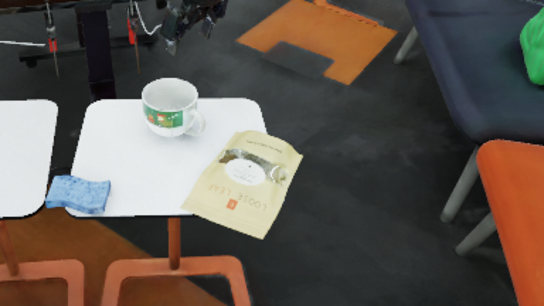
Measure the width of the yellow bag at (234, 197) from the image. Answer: 16.5 cm
